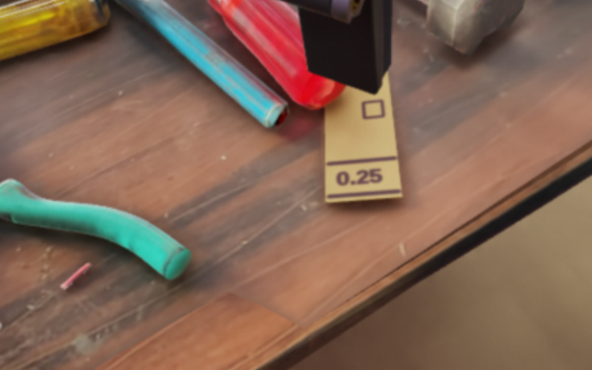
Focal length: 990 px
the depth at the long yellow screwdriver at pixel (x=32, y=27) (m)? Depth: 0.487 m.
How far away from the viewer does the teal handled long nose pliers at pixel (x=20, y=202) sit (m)? Somewhere near 0.418 m.
What's the depth to point (x=332, y=222) (m)? Somewhere near 0.415 m.
Tell me how far into the scene point (x=87, y=140) sits, measured from the camera. Measure in m. Approximately 0.459 m.
Please report the distance between the lens and point (x=369, y=242). Measure in m. Point (x=369, y=242) sits about 0.407 m away.
Point (x=105, y=304) is how far from the camera (m)? It's roughly 0.400 m from the lens.
How far does the camera sit from point (x=263, y=157) (m)? 0.441 m from the camera.
